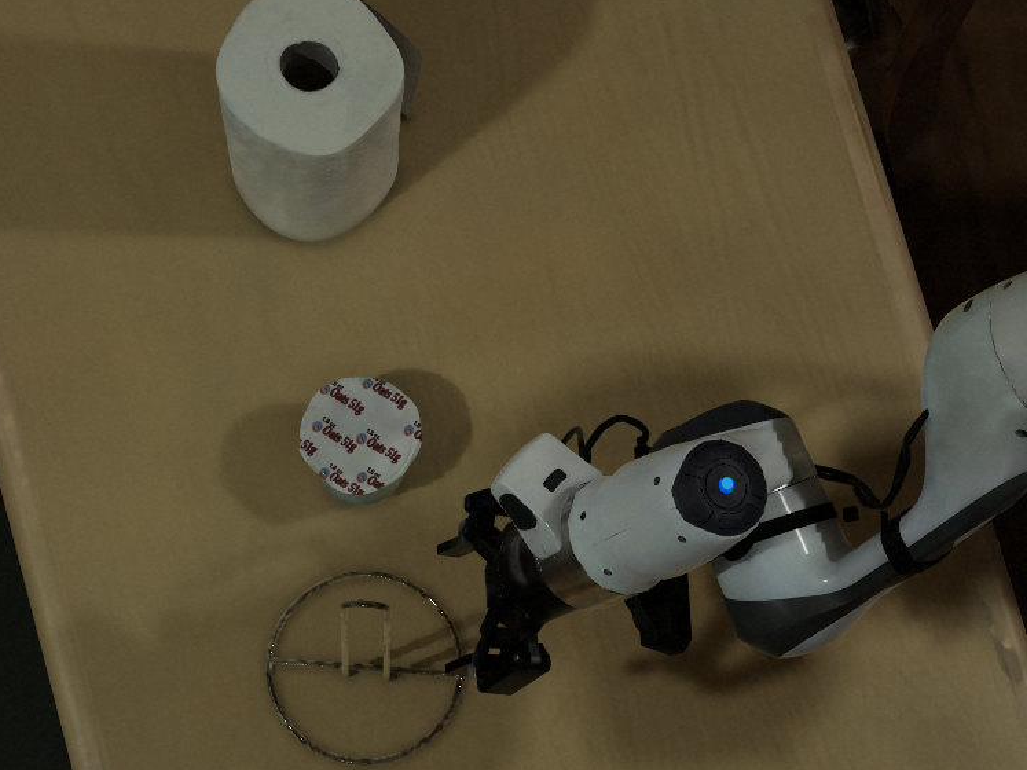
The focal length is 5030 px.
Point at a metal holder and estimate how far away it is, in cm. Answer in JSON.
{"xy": [344, 619], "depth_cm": 377.6}
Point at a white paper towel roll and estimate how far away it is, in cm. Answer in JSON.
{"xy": [318, 72], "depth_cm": 391.8}
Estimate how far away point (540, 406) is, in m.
4.056
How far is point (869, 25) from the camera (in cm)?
450.1
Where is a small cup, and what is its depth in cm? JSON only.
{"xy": [359, 451], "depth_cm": 396.5}
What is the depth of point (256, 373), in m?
4.065
